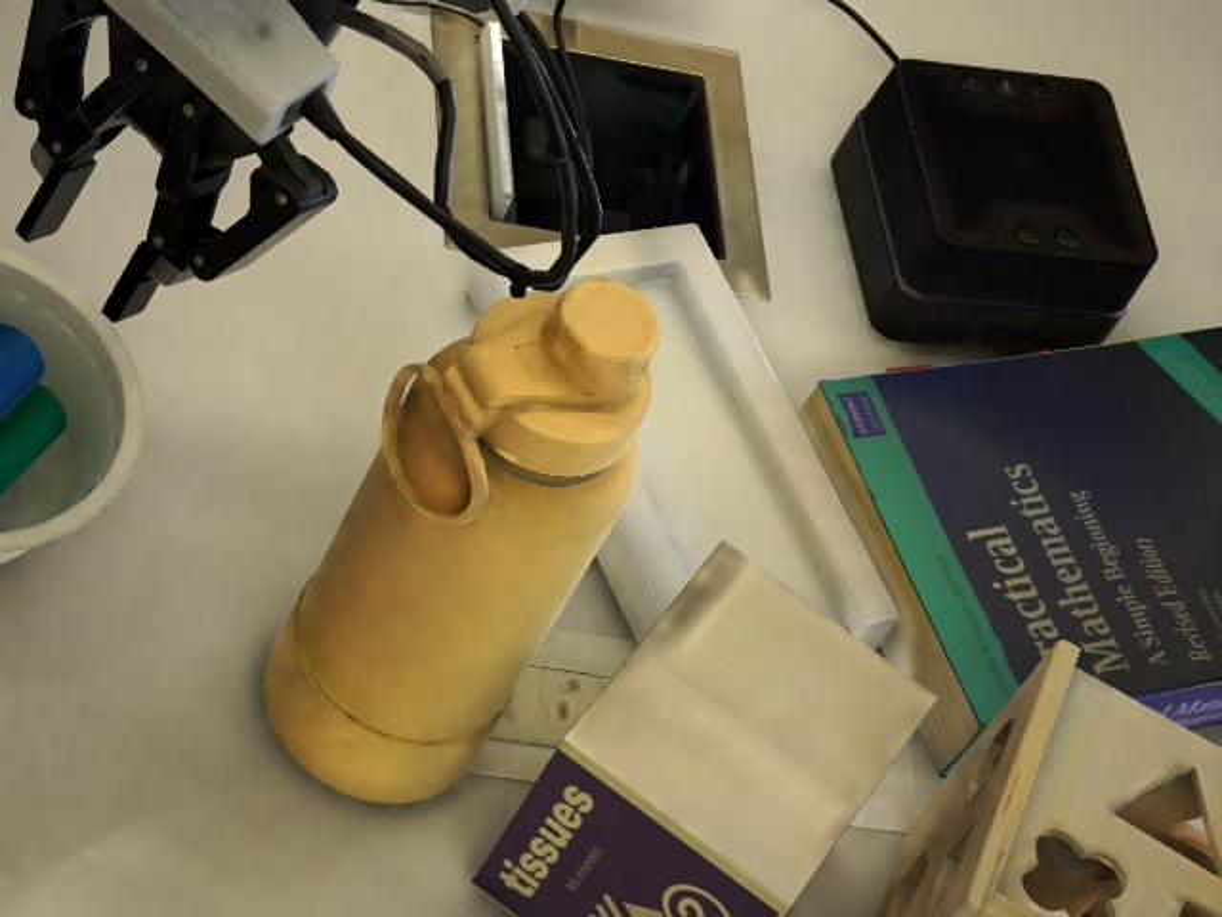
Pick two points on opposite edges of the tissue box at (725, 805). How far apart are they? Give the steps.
Real size ≈ 10.6 cm
Edges: (588, 705), (815, 872)
Apparent size = √((815 − 588)² + (872 − 705)²) = 282 px
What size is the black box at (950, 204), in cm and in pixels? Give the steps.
Real size ≈ 15.1 cm
Edges: (836, 193), (1151, 224)
Apparent size = √((1151 − 836)² + (224 − 193)²) = 317 px
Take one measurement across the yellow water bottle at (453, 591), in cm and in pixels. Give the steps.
Real size ≈ 8.9 cm
Edges: (340, 525), (541, 642)
Apparent size = √((541 − 340)² + (642 − 525)²) = 233 px
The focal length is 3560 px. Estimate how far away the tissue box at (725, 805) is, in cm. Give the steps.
Depth = focal length × real size ÷ apparent size = 3560 × 10.6 ÷ 282 = 133.8 cm
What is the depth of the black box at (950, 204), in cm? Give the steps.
Depth = focal length × real size ÷ apparent size = 3560 × 15.1 ÷ 317 = 169.6 cm
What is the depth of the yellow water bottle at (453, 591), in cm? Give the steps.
Depth = focal length × real size ÷ apparent size = 3560 × 8.9 ÷ 233 = 136.0 cm
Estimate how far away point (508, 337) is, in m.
1.268
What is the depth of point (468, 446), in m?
1.260
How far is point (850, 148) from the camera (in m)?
1.712
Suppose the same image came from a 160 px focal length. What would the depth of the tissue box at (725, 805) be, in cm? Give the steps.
Depth = focal length × real size ÷ apparent size = 160 × 10.6 ÷ 282 = 6.0 cm
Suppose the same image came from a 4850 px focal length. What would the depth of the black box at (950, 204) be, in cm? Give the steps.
Depth = focal length × real size ÷ apparent size = 4850 × 15.1 ÷ 317 = 231.0 cm
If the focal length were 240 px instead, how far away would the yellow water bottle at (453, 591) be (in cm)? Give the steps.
Depth = focal length × real size ÷ apparent size = 240 × 8.9 ÷ 233 = 9.2 cm
